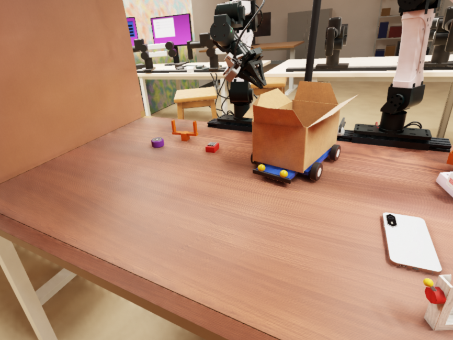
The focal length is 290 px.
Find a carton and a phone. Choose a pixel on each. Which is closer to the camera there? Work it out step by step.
Carton: pixel (274, 120), depth ~ 70.8 cm
Phone: pixel (410, 239), depth ~ 51.7 cm
Compare the depths: 51.7 < 70.8
Closer: phone
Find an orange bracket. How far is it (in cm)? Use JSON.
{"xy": [183, 134], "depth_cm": 108.0}
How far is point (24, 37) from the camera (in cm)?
91.1
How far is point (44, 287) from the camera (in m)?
1.417
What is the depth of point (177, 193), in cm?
75.5
